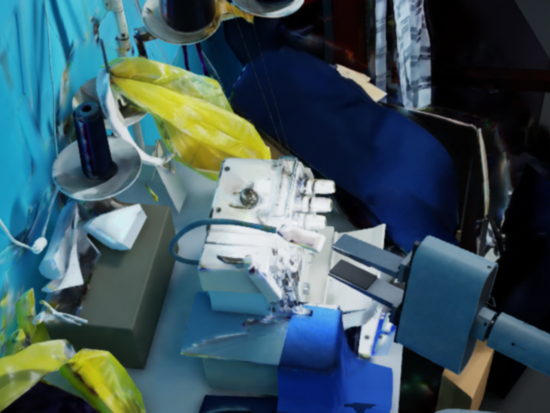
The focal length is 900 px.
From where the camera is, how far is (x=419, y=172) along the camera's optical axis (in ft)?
4.410

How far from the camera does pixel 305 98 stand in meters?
1.473

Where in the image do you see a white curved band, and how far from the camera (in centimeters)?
(101, 89), 124.8 centimeters

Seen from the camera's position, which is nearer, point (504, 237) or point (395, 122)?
point (395, 122)

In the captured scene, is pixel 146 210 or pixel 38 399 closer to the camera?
pixel 38 399

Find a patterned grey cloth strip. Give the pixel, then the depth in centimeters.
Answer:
(418,73), 203.1 centimeters

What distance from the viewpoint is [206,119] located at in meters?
1.307

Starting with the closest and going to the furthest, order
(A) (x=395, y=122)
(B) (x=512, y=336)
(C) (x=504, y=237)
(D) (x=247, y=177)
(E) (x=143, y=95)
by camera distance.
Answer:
(B) (x=512, y=336)
(D) (x=247, y=177)
(E) (x=143, y=95)
(A) (x=395, y=122)
(C) (x=504, y=237)

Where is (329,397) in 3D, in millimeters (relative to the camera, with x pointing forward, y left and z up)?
(1102, -67, -234)

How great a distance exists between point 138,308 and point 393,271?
0.338 m

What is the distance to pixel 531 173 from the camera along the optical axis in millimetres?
1849

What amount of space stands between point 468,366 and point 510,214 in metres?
0.311

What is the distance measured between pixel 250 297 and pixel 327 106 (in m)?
0.448

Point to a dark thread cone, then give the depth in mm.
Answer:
(95, 144), 1156 mm

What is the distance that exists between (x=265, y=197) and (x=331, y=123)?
327mm

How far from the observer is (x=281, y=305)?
113.4cm

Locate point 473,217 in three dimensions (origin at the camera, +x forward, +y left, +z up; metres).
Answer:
(1.830, -0.404, -0.022)

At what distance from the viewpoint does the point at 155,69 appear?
127.9 centimetres

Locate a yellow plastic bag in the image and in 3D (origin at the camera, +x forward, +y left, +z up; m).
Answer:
(154, 87), at (1.265, 0.170, 0.167)

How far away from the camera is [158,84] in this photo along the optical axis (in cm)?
128.1

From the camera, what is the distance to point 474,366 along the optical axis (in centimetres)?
177.5
